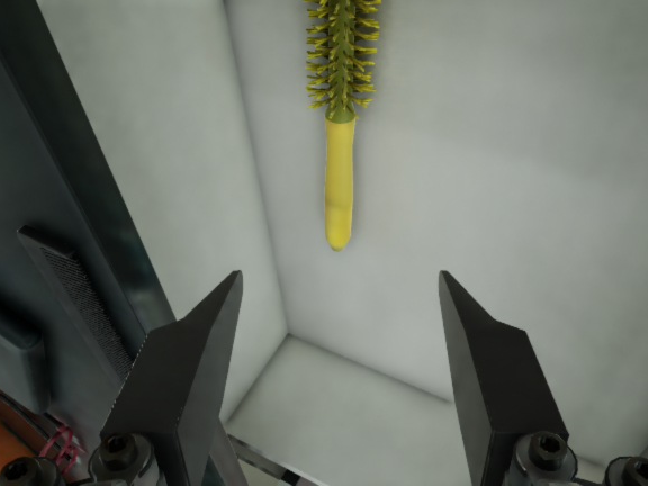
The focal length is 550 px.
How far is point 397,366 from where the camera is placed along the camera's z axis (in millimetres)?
497

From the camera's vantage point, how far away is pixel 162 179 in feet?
1.056

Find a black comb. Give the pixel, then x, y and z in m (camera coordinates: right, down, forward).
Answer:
(47, 255), at (-0.101, 0.005, 0.207)

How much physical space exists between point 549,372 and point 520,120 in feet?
0.691

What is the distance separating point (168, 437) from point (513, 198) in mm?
263

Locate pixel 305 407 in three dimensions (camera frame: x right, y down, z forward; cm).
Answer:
(-1.6, 15.0, 50.0)

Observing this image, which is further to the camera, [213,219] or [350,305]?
[350,305]

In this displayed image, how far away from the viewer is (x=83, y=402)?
0.376 metres

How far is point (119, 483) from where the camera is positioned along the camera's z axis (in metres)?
0.075

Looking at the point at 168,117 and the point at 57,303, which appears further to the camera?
the point at 168,117

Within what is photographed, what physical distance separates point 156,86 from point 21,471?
24.7 cm

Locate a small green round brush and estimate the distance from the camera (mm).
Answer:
(334,185), 340 mm

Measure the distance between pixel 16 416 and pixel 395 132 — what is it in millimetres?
520

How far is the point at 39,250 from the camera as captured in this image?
0.205m

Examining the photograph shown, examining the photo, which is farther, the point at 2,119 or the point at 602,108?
the point at 602,108

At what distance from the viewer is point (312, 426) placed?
0.487 metres

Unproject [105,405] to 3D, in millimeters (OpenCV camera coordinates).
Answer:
(-137, 102, 352)

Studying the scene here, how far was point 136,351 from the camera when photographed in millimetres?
246

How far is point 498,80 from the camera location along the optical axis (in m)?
0.268
